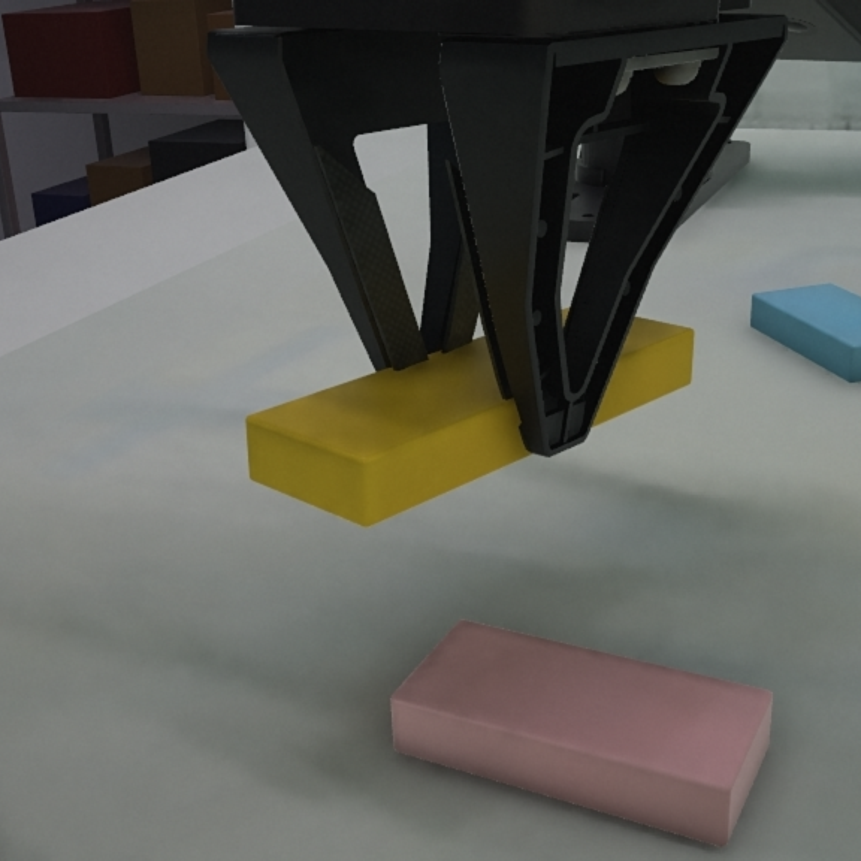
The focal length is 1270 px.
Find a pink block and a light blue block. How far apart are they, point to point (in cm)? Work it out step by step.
Pink block: pixel (561, 743), depth ≈ 21.9 cm
Light blue block: pixel (834, 332), depth ≈ 40.4 cm
Gap across the image ≈ 14.4 cm
Depth gap = 40.4 − 21.9 = 18.5 cm
Total distance = √(gap across the image² + depth gap²) = √(14.4² + 18.5²) = 23.4 cm
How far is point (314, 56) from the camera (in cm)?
21.9
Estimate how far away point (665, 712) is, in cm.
22.5
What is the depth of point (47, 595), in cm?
30.4
